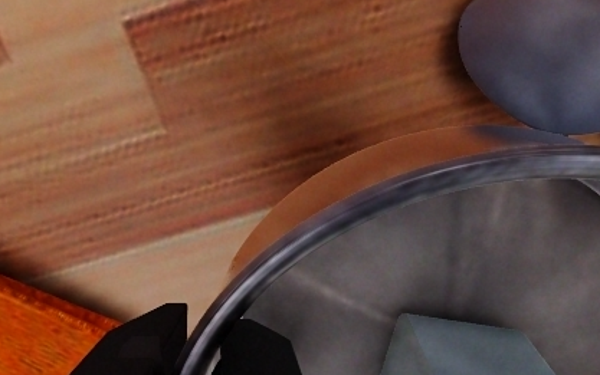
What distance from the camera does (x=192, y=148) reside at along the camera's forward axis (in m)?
0.133

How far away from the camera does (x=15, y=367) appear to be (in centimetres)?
14.8

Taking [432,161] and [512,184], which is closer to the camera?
[432,161]

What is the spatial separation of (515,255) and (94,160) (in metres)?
0.105

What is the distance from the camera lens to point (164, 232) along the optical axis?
14.2 centimetres

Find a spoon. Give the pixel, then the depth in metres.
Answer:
(563,85), 0.118 metres

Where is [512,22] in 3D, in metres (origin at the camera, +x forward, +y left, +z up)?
(0.116, -0.049, 0.038)

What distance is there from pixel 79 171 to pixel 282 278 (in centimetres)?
7.3

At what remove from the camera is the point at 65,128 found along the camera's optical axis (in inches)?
5.04

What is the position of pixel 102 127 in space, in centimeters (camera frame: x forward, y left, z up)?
(12.9, 5.3, 1.6)

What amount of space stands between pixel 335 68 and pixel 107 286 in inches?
3.68

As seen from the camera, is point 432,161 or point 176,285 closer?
point 432,161

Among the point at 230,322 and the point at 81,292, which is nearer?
the point at 230,322

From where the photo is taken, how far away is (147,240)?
0.468 ft

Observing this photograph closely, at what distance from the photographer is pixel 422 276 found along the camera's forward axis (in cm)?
9.5

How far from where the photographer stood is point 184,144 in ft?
0.433

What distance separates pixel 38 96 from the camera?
0.124 m

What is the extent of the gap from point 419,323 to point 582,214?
35mm
